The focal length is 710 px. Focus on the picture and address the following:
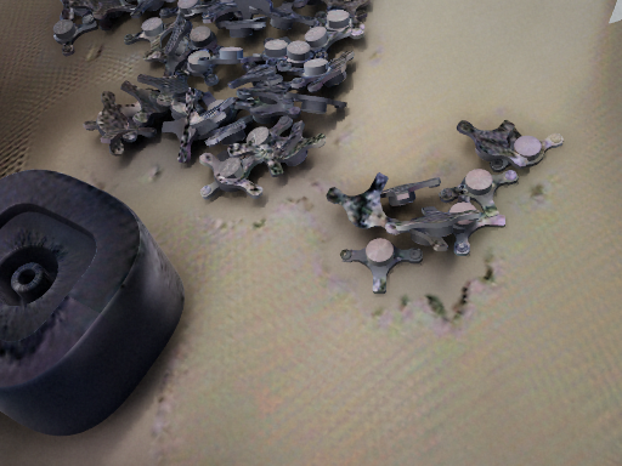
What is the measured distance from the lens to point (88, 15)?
375mm

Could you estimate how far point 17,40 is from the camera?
1.241 feet

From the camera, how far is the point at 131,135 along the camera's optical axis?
316mm

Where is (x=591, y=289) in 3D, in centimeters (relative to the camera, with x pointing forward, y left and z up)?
(26.3, -10.4, -2.1)

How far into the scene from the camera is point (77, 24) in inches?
14.74

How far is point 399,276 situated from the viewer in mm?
279

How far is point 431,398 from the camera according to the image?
0.822ft

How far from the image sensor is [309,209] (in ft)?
0.96

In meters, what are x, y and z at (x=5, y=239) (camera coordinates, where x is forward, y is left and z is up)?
(0.256, 0.110, -0.002)

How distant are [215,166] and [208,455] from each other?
117 mm

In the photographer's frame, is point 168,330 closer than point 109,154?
Yes

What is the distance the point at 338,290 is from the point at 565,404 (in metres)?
0.09

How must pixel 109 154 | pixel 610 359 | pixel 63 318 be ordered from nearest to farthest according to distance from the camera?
pixel 63 318 → pixel 610 359 → pixel 109 154

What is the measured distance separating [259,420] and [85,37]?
0.750 feet

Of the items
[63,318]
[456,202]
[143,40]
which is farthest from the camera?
[143,40]

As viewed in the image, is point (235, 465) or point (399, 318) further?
point (399, 318)

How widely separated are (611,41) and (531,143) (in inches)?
3.02

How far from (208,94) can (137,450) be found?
164 millimetres

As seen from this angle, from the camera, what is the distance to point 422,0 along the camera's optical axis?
13.67 inches

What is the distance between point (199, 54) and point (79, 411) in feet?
0.58

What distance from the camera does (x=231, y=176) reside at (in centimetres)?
29.4

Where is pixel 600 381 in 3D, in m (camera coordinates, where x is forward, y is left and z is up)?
(0.245, -0.100, -0.051)
